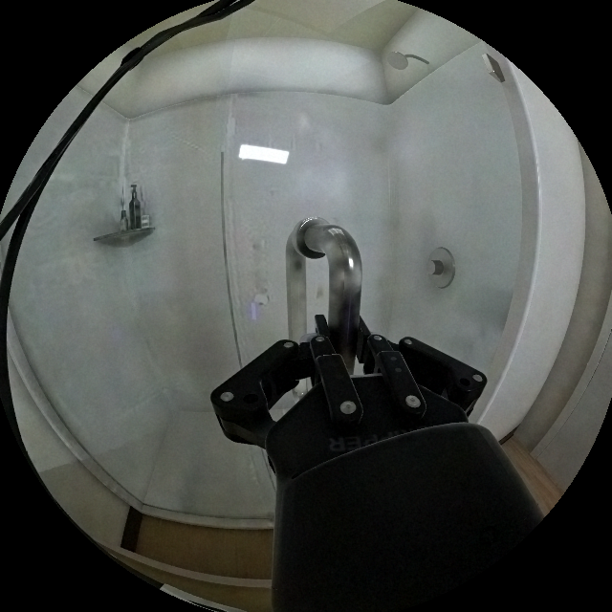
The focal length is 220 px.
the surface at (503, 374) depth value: 47.3 centimetres
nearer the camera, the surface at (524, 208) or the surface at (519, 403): the surface at (524, 208)
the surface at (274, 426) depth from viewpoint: 7.0 centimetres
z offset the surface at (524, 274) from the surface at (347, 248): 27.0 centimetres
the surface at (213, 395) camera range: 7.8 centimetres
